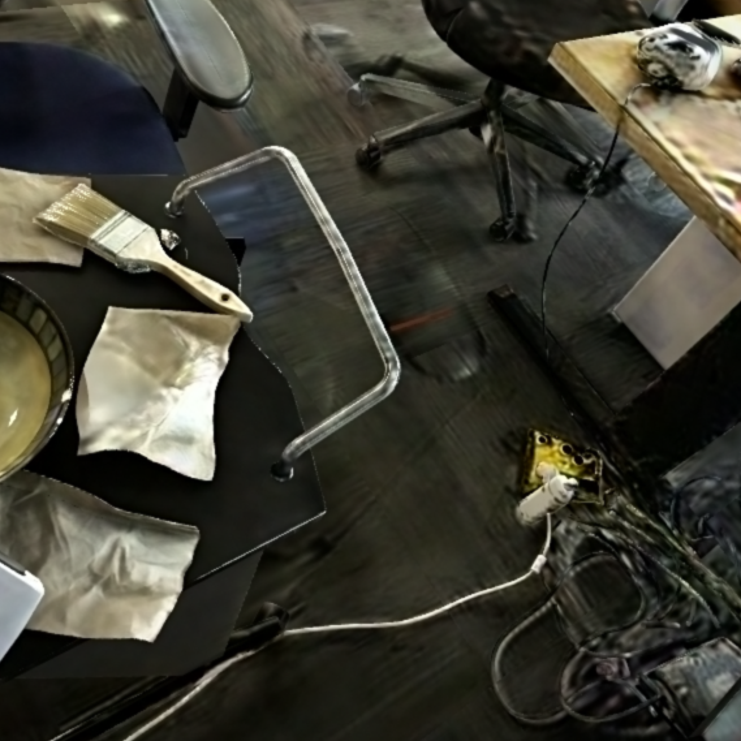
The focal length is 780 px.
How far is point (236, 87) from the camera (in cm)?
101.2
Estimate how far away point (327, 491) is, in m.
1.43
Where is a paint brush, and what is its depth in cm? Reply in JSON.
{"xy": [112, 242], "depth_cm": 69.2}
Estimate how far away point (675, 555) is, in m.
1.59
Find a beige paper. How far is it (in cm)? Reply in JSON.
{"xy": [136, 371], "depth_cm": 64.6}
